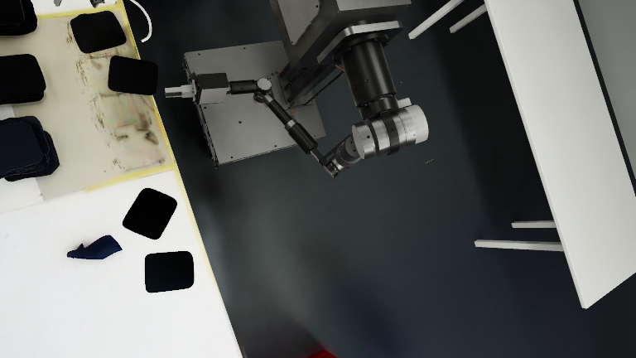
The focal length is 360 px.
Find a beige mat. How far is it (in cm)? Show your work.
Location: (92, 142)
Edges: (52, 14), (108, 182)
Size in pixels = sqrt((108 - 52)**2 + (182 - 14)**2) = 177 px
Real size ~ 51.0 cm
Depth = focal length * real size / size in pixels = 360 * 51.0 / 177 = 103.7 cm
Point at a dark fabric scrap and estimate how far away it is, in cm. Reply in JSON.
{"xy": [103, 246], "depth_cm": 101.4}
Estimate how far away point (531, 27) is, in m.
1.903
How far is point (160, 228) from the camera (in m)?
1.083
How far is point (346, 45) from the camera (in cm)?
75.9
